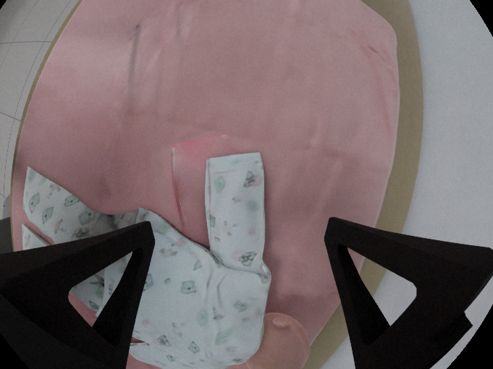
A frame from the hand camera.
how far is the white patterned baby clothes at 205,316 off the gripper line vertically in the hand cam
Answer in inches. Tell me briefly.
Roughly 6.0 in down.

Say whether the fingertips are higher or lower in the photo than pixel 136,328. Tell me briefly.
The fingertips are higher in the photo.

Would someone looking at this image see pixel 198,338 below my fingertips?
Yes.

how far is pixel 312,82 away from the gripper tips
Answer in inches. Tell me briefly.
10.3 in away.

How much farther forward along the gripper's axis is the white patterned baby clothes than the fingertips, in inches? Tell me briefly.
Looks like 1.4 in.

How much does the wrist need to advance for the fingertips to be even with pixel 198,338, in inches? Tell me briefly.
Roughly 0.6 in ahead of the tips.

